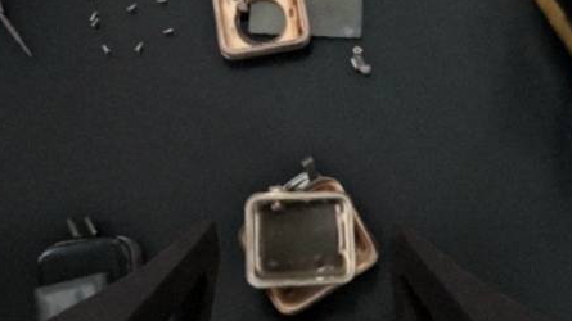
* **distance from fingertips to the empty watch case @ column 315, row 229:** 3 centimeters
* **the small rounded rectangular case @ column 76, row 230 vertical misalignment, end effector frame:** down by 2 centimeters
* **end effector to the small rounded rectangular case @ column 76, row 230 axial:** 3 centimeters
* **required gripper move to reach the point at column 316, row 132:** right by 0 centimeters; up by 0 centimeters; forward by 6 centimeters
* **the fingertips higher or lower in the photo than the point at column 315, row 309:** higher
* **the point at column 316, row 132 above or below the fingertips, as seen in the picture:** above
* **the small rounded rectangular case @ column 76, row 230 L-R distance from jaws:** left by 9 centimeters
